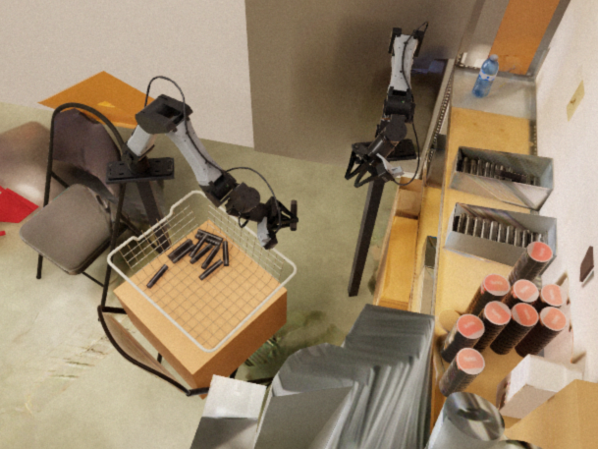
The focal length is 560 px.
From the grey folding chair located at (76, 140) to point (395, 378) it is 1.66 m.
The range from the camera to point (362, 245) is 2.33 m.
Between the sheet metal duct located at (210, 446) and point (395, 378), the one more in the foreground is point (395, 378).
Given point (457, 349) and the red hand truck located at (14, 206), the farther one from the lens is the red hand truck located at (14, 206).
Of the grey metal bin located at (490, 248) and point (235, 345), the camera is closer to the grey metal bin located at (490, 248).
The camera sees the grey folding chair located at (76, 140) at a depth of 2.32 m.
Depth comparison of point (518, 107) and point (472, 318): the farther is point (518, 107).
The camera's distance to point (257, 318) comes out to 1.89 m.
